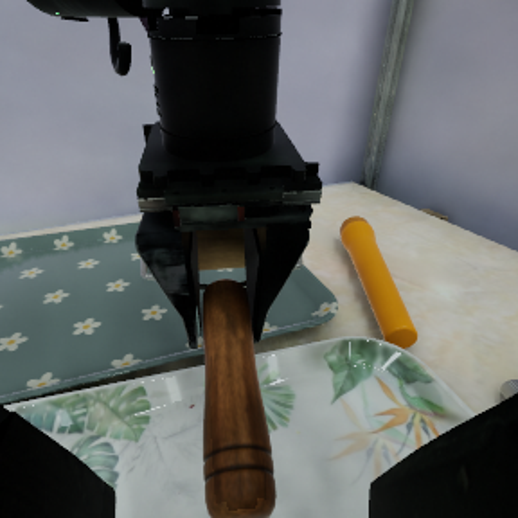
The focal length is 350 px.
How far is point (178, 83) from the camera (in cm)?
14.4
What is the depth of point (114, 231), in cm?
54.2
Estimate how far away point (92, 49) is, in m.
0.520
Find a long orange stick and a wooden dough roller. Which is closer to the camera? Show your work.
Long orange stick: at (366, 265), depth ≈ 41.7 cm
Wooden dough roller: at (231, 335), depth ≈ 17.4 cm
Depths: 17.4 < 41.7
Answer: wooden dough roller
